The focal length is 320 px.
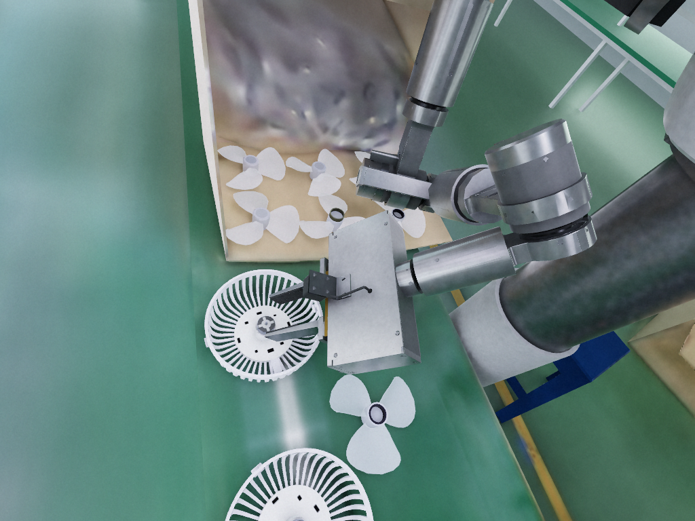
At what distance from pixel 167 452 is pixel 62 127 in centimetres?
61.4

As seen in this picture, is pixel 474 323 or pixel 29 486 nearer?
pixel 29 486

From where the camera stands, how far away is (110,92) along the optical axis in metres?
0.687

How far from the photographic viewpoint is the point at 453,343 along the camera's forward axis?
575 millimetres

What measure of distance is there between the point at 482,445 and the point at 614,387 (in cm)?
161.7

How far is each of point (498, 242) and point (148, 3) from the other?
118.7cm

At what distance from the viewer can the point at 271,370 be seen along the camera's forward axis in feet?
1.514

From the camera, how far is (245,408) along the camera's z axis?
43.2 cm

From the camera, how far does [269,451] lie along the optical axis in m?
0.413

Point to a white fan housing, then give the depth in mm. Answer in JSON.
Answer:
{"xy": [309, 501], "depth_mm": 389}

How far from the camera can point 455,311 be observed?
64.0cm

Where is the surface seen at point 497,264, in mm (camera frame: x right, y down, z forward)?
(130, 3, 281)

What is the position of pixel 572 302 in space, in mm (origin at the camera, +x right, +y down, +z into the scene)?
(288, 54, 412)

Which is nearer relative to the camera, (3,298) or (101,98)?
(3,298)

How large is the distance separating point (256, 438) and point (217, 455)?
47 mm

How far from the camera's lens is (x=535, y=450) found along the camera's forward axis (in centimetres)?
131.5

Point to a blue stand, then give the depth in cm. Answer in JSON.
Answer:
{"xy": [590, 363], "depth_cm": 106.5}

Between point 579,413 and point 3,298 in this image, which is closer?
point 3,298

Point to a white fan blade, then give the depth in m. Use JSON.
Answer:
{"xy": [372, 435], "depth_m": 0.447}

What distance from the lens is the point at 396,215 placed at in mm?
670
